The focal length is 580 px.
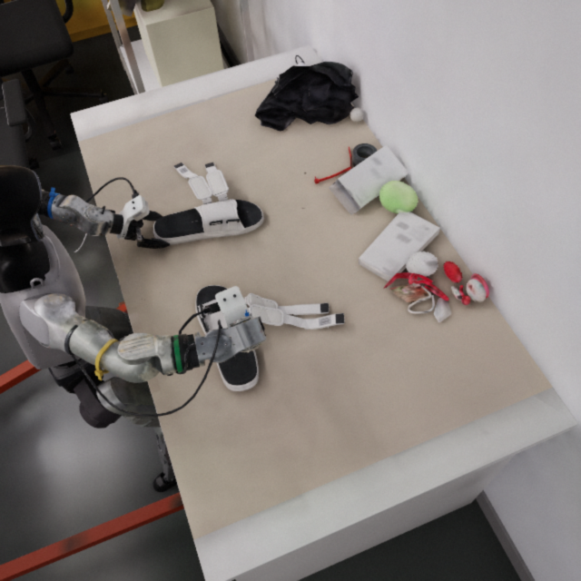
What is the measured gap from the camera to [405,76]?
1.350m

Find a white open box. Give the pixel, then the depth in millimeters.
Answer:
[359,178], 1470 millimeters

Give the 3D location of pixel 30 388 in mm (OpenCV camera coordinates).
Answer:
(-936, 354, 2097)

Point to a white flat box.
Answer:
(380, 252)

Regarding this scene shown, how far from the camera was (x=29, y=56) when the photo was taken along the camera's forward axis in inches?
96.33

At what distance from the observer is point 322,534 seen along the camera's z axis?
1.064 m

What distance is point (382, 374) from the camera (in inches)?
48.39

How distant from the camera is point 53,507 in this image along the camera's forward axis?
1.867 m

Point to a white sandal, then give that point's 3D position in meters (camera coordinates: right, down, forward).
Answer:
(184, 229), at (-0.260, -0.151, 1.434)

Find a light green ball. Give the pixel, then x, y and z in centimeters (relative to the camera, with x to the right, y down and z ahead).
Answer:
(402, 192), at (27.6, -24.0, 143.5)

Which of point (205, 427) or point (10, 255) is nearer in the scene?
point (10, 255)

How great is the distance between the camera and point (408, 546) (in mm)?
1759

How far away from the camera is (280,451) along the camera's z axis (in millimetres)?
1149

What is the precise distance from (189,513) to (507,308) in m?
0.782

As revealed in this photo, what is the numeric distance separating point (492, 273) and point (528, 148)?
1.109 feet

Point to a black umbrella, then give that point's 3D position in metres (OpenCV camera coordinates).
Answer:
(333, 90), at (0.119, -0.552, 1.608)

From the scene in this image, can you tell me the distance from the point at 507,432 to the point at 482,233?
0.418m

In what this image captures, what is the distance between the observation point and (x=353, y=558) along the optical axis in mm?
1748

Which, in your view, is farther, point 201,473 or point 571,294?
point 201,473

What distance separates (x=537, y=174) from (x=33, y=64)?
223.3cm

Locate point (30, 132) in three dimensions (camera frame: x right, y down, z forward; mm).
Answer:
(-1033, -629, 2317)

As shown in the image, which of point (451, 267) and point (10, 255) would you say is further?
point (451, 267)
